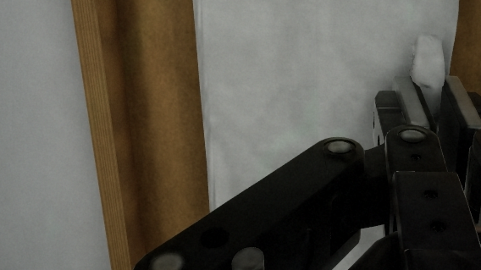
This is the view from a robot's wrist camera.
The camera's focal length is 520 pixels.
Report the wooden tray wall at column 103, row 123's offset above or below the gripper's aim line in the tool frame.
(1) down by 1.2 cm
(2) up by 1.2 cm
1
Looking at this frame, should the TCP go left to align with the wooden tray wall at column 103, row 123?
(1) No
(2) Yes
2
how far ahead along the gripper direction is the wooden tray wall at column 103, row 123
1.1 cm.
